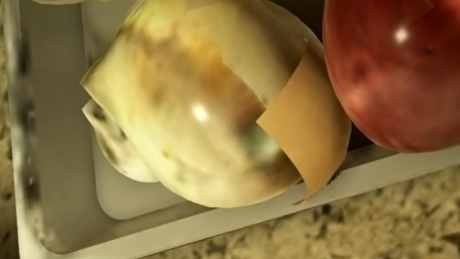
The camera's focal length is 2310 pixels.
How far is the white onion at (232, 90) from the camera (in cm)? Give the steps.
Real span ~ 7.8 cm
Endpoints: (143, 163), (310, 29)
Span in the image = sqrt((310 - 143)**2 + (163 - 29)**2) = 214 px
Distance from the camera = focal length * real span / span in the image = 2310 * 7.8 / 214 = 84.2 cm
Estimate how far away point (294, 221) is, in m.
0.876
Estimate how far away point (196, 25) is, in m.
0.810
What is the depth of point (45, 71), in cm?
94.6
